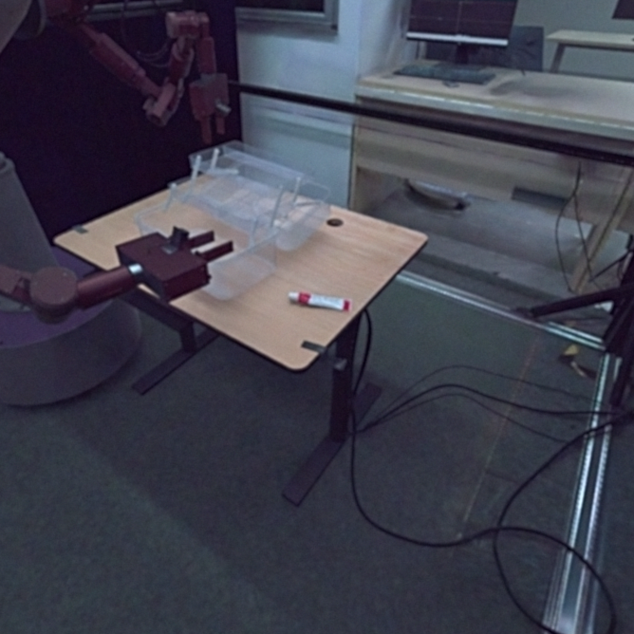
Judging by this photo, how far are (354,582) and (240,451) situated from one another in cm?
47.5

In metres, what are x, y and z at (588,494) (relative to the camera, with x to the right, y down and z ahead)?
(0.747, 0.486, 1.224)

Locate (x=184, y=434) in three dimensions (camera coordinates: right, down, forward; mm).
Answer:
(-420, 370, 1370)

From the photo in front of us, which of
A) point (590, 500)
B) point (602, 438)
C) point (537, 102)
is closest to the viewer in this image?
point (590, 500)

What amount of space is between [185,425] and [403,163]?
1.54 meters

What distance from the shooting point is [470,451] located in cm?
134.6

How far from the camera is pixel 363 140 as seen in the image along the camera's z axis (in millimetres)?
2124

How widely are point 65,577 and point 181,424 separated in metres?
0.48

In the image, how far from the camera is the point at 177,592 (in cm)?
104.2

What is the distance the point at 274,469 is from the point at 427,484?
443mm

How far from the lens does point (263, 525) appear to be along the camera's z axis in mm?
1165

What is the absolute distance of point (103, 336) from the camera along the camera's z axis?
1.38m

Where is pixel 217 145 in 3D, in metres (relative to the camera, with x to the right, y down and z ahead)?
(-0.558, -0.963, 2.375)

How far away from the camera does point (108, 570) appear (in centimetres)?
107.3

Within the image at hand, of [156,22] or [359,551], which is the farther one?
[156,22]

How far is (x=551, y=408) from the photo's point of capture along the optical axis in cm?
147.5

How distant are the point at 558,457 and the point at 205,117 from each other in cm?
147.5

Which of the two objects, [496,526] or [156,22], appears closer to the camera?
[496,526]

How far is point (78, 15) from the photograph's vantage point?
122.2 cm

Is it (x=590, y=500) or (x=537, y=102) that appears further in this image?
(x=537, y=102)

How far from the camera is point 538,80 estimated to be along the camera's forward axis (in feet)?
6.57

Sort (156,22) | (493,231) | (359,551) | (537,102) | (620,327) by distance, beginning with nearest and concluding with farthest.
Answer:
(359,551) → (620,327) → (537,102) → (156,22) → (493,231)

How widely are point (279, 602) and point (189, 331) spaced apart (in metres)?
0.88
